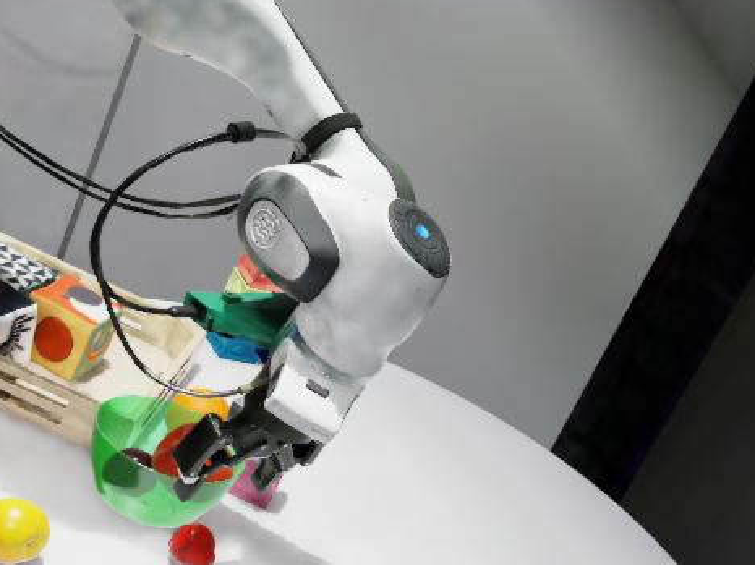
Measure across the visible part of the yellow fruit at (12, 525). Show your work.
True size ≈ 5.7 cm
Endpoints: (12, 499), (12, 564)
Size in pixels = 564 - 499 = 65 px
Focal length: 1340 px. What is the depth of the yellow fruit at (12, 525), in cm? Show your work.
Depth = focal length · true size / size in pixels = 1340 · 5.7 / 65 = 117.5 cm
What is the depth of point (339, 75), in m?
2.293
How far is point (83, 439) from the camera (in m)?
1.396
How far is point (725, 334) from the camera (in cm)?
256.2
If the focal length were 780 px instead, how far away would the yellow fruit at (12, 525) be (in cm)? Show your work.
Depth = focal length · true size / size in pixels = 780 · 5.7 / 65 = 68.4 cm
